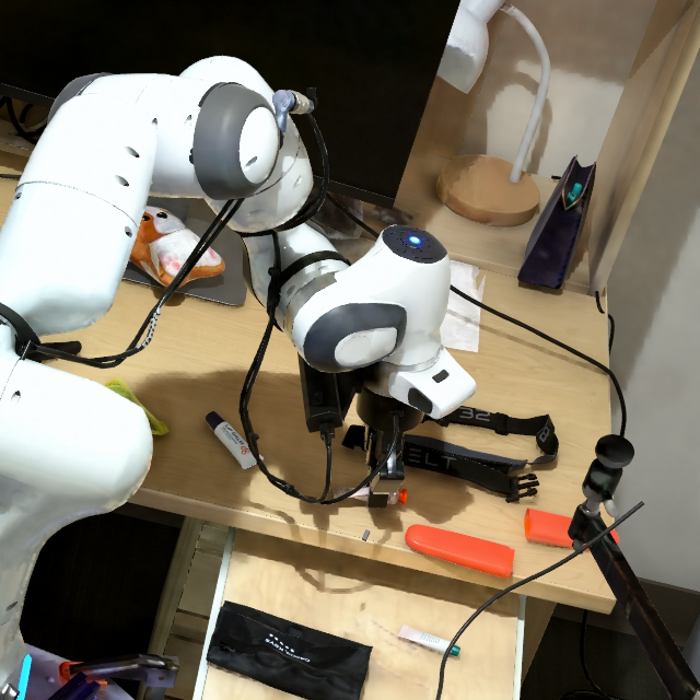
- Depth reading at the black pouch at pixel (270, 644)?
- 2.69 m.
- What's the distance from my viewpoint to the dark blue pouch at pixel (570, 197)?
- 3.18 m.
- Kindly provide the distance between the desk lamp at pixel (462, 193) and the black pouch at pixel (270, 644).
- 0.83 m.
- How far does the camera sit from the red case at pixel (451, 546)?
- 2.79 m.
